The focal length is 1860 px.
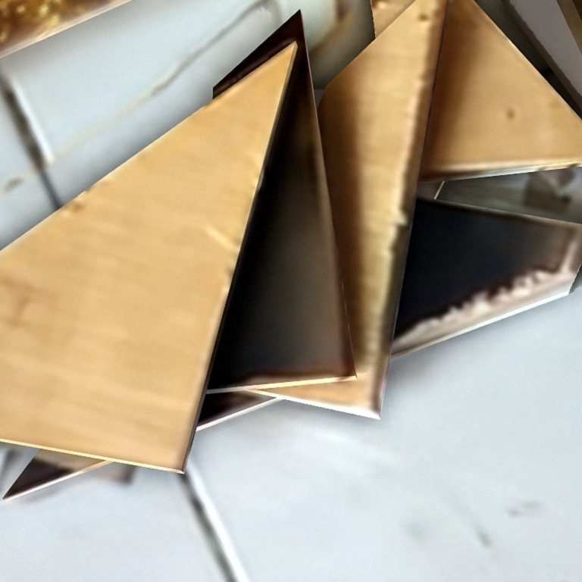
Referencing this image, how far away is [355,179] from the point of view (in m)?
0.528

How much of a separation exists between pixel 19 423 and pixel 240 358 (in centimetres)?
6.3

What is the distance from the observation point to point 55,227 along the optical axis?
0.529 m

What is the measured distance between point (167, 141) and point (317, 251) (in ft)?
0.181

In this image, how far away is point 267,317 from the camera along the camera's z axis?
0.514 m

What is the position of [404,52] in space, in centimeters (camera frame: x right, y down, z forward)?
(3.3, -6.9, 53.8)

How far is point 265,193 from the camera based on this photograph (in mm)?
526

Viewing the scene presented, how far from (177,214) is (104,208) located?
21 mm

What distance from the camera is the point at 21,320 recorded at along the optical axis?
0.522 meters

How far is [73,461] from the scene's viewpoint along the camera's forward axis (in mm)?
514

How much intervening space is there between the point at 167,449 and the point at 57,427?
0.105 feet

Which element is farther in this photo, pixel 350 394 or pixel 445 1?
pixel 445 1

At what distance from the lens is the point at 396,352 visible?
51.8 centimetres

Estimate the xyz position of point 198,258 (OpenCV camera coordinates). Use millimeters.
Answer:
(-26, -9, 519)

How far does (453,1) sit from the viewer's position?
0.547m
